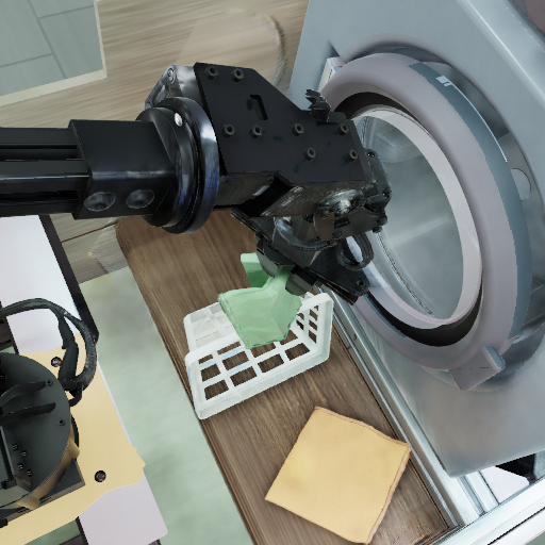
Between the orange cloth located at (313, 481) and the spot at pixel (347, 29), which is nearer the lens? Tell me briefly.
I'd say the spot at pixel (347, 29).

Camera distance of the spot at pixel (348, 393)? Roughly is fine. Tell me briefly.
0.63 metres, roughly.

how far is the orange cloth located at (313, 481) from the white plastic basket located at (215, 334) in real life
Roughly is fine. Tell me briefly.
About 0.17 metres, straight-line.

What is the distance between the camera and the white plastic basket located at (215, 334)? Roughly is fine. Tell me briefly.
Estimated at 0.62 metres.

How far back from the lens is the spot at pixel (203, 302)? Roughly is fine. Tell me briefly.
It's roughly 0.65 metres from the lens.

